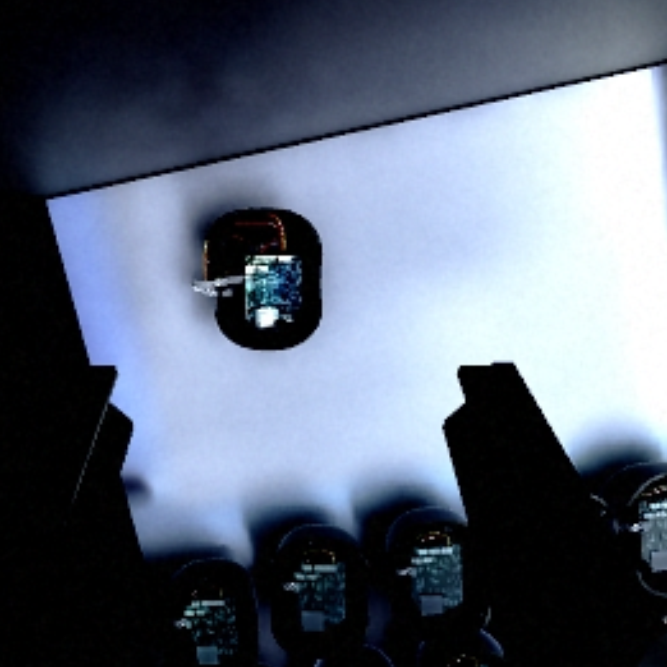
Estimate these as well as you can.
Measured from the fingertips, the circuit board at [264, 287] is 8.4 inches away.
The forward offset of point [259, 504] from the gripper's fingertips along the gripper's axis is 4.9 inches.
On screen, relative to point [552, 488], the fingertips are higher.
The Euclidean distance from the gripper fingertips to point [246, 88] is 5.1 inches.
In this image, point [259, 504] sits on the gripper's left.
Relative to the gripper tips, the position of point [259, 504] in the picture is lower.
